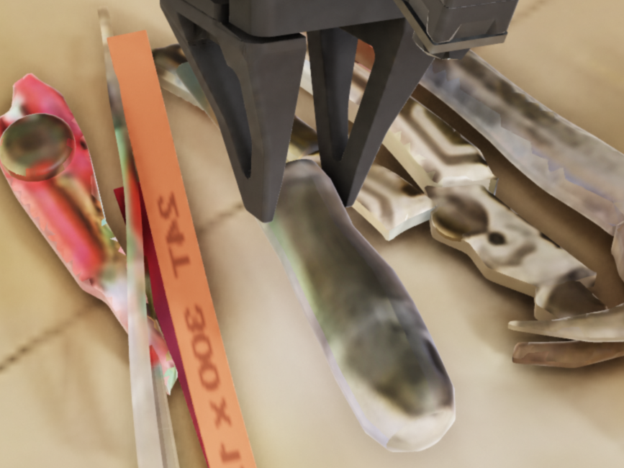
nearer of the red utility knife at (55, 202) and point (254, 9): point (254, 9)
distant one of point (478, 122), the screwdriver at (399, 413): point (478, 122)
the orange hacksaw blade at (215, 435) distance from viewpoint: 67.7 centimeters
point (228, 0)/point (417, 167) closer to camera: point (228, 0)
direct distance the orange hacksaw blade at (215, 435)–the red utility knife at (55, 202): 10.8 centimeters
point (620, 348) camera distance: 69.2 centimeters
dist point (417, 167) to the screwdriver at (399, 413): 12.5 centimeters
depth to point (225, 46): 63.0 centimeters
